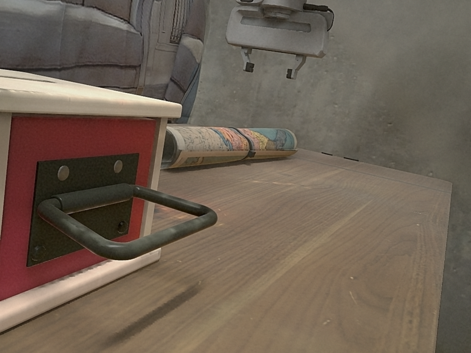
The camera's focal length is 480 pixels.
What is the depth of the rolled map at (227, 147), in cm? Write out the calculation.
Physical span: about 5.8 cm
Opposite edges: (226, 127), (229, 161)
Apparent span = sqrt((229 - 226)^2 + (161 - 127)^2) = 34 px
Distance from the camera = focal length * physical span / apparent span = 480 * 5.8 / 34 = 81.9 cm
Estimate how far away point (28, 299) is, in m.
0.234
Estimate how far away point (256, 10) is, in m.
0.892
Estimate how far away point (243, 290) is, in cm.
31.5
